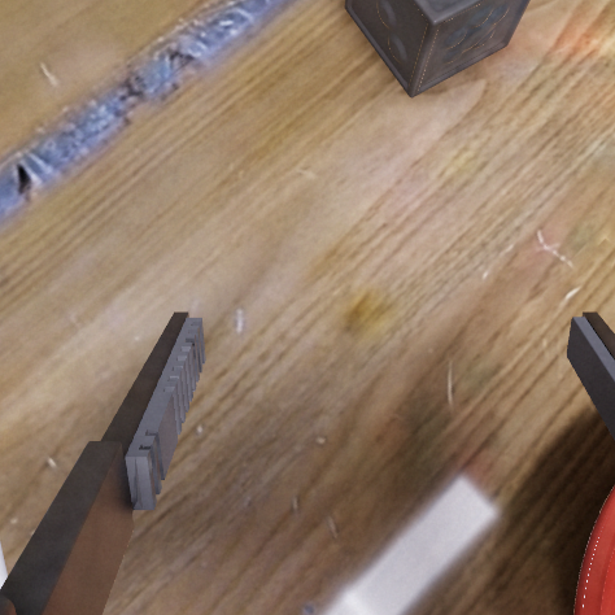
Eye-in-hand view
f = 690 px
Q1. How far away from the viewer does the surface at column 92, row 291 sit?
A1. 10.8 inches

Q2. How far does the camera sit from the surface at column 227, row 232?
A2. 11.1 inches

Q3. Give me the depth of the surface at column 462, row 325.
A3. 10.8 inches

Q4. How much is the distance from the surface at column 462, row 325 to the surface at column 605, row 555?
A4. 3.9 inches

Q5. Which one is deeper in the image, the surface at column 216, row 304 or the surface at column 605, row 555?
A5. the surface at column 216, row 304

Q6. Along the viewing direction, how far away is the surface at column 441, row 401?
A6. 10.5 inches

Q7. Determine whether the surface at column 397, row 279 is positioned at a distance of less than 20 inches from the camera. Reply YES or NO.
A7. YES

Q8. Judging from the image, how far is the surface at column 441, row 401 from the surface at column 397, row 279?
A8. 2.0 inches

